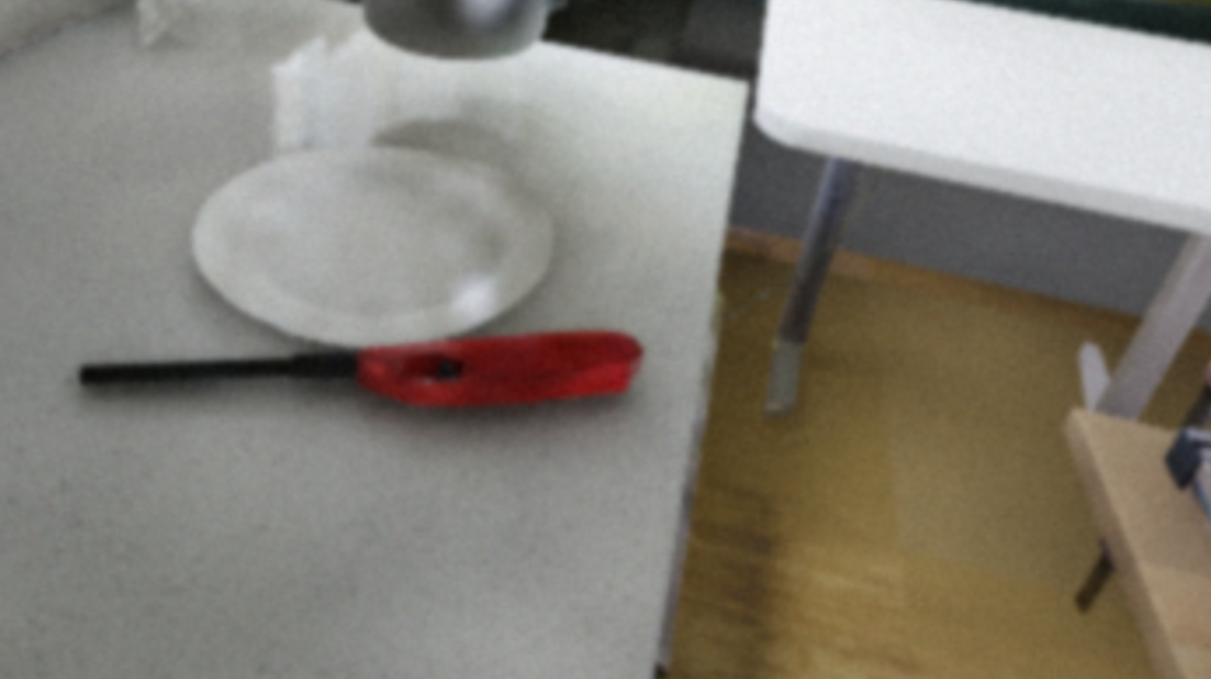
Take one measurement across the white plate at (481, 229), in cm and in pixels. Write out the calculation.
Real size ≈ 22.0 cm
Opposite edges: (192, 246), (553, 246)
Apparent size = 553 - 192 = 361 px
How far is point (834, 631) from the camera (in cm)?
143.6
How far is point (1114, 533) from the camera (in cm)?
73.3
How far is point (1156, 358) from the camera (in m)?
1.78
